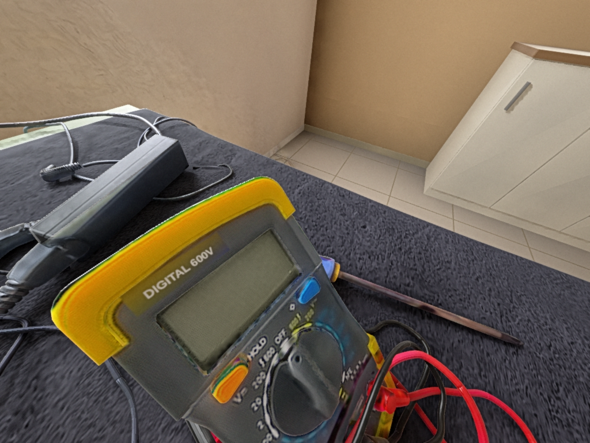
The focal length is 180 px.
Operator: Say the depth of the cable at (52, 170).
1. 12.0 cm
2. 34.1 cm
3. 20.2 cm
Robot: 3
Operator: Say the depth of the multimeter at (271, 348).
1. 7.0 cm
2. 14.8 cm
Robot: 1
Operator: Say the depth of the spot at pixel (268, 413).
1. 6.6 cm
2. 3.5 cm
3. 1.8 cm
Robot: 1
